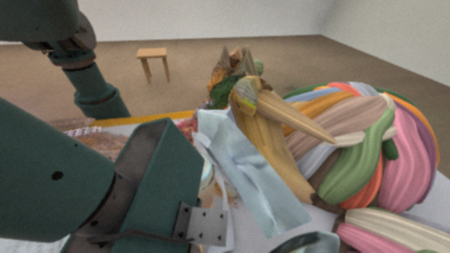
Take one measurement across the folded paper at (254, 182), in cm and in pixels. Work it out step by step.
Physical span: about 22.3 cm
Edge pixels: (201, 110), (290, 230)
Apparent span = sqrt((290 - 201)^2 + (230 - 110)^2) = 149 px
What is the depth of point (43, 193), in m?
0.063
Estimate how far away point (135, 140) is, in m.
0.144
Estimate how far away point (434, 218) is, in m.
0.396
